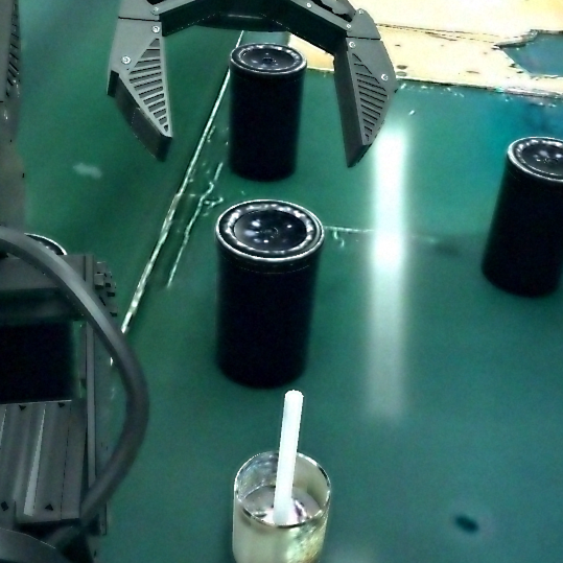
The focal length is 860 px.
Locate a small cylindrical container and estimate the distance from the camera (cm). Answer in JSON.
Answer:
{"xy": [289, 543], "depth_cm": 40.0}

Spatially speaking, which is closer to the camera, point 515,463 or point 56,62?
point 515,463

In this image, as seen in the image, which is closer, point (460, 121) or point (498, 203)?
point (498, 203)

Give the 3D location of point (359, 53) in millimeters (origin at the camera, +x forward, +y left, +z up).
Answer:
(507, -47, 135)

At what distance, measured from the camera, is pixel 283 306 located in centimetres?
49.1

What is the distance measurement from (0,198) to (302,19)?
0.28 metres

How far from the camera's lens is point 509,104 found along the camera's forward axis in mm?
881

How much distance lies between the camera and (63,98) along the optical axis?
82.4 centimetres

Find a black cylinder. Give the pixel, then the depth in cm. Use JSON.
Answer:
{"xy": [542, 250], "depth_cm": 59.3}

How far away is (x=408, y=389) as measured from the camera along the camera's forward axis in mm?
538

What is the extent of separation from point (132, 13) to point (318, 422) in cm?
25.6

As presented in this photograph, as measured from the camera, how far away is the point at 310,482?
0.43 m

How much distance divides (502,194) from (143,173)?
11.82 inches

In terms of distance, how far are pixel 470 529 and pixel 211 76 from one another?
0.58 m

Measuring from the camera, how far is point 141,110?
45.3 centimetres

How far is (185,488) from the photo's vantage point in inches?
18.37

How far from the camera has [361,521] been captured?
456 millimetres

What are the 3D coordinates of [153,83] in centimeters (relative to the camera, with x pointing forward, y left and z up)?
(46.2, 6.9, 10.7)

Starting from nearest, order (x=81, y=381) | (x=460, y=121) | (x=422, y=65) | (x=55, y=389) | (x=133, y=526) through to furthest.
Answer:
(x=81, y=381), (x=133, y=526), (x=55, y=389), (x=460, y=121), (x=422, y=65)
